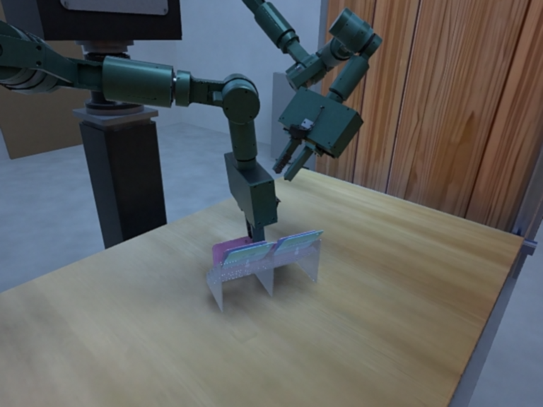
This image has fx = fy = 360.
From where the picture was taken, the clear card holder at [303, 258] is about 74.4 centimeters away.
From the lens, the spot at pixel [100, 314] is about 62.3 centimeters away.
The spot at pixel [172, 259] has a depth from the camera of 77.4 centimeters.
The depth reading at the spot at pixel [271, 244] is 59.4 centimeters.
